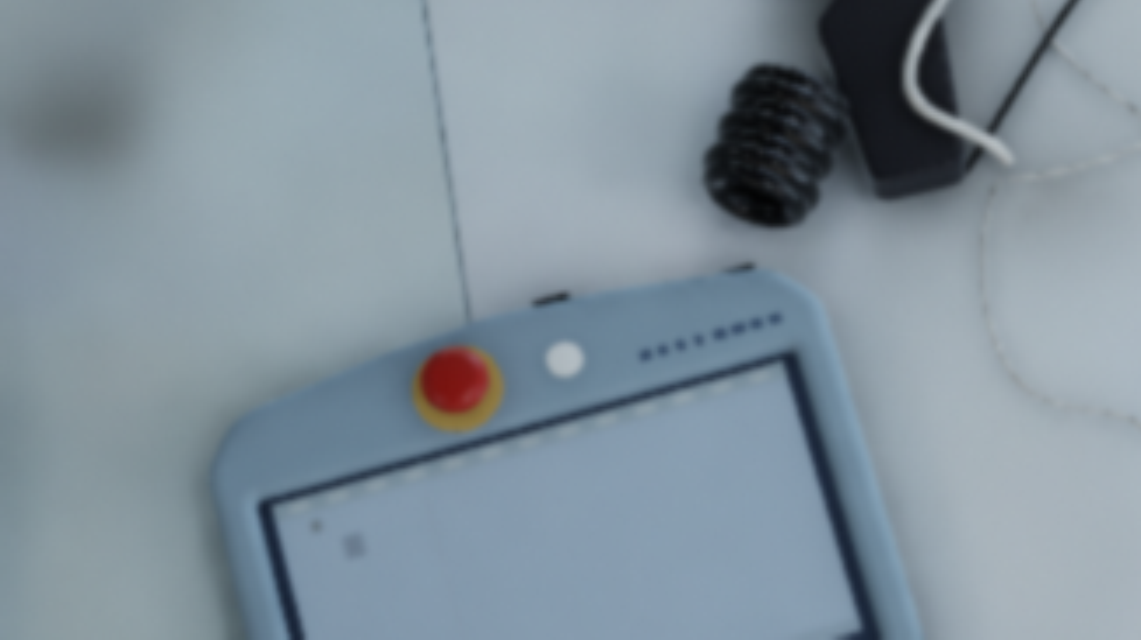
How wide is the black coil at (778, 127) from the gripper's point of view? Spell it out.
Six centimetres.
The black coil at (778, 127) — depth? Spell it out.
Two hundred fifty-six centimetres.
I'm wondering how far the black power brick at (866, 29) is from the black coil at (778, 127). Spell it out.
Eight centimetres.
